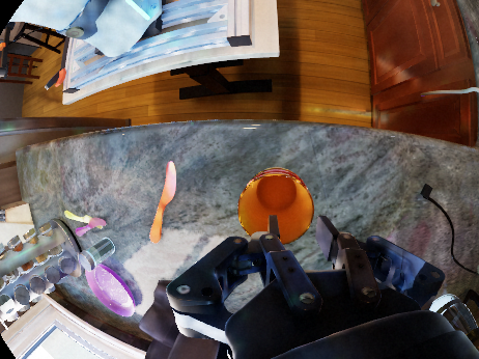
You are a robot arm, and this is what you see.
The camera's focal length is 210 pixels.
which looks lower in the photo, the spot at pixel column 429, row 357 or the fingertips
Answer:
the spot at pixel column 429, row 357
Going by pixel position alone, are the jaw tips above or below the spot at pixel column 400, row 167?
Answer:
below
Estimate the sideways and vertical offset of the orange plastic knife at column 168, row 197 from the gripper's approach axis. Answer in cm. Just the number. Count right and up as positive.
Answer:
[-19.5, -3.1]
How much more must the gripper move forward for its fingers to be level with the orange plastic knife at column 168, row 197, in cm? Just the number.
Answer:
17.1
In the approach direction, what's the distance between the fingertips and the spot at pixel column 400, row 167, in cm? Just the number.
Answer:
14.3
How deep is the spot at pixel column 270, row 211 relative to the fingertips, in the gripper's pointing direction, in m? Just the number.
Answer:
0.111
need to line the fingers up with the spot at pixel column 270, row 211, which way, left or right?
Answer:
left
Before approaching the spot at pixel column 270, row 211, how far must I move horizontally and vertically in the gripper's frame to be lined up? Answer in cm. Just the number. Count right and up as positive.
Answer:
[-1.7, -3.0]
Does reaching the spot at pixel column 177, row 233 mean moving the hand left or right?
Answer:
left
